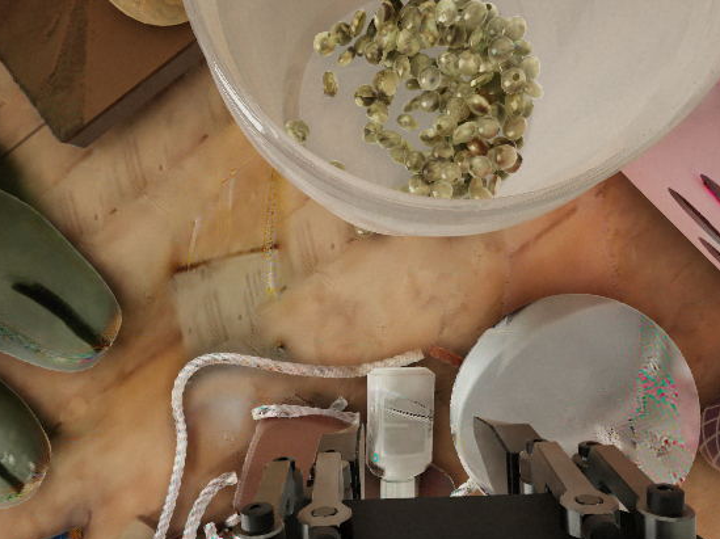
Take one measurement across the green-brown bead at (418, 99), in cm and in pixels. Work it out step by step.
Real size ≈ 8.4 cm
Endpoints: (355, 99), (532, 99)
Apparent size = 532 - 355 = 177 px
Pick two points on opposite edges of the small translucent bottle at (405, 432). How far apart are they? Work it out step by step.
Real size ≈ 3.3 cm
Endpoints: (367, 432), (432, 433)
Apparent size = √((432 - 367)² + (433 - 432)²) = 65 px
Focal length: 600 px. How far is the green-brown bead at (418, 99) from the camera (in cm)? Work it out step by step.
Distance from the camera = focal length · real size / apparent size = 600 · 8.4 / 177 = 28.5 cm
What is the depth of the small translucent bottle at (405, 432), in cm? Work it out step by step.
Distance from the camera = focal length · real size / apparent size = 600 · 3.3 / 65 = 30.5 cm
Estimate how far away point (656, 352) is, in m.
0.280
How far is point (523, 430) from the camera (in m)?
0.187
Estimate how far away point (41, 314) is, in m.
0.291
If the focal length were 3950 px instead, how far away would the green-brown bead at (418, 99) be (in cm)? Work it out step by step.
Distance from the camera = focal length · real size / apparent size = 3950 · 8.4 / 177 = 187.5 cm
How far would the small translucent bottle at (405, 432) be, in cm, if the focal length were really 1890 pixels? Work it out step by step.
Distance from the camera = focal length · real size / apparent size = 1890 · 3.3 / 65 = 96.0 cm
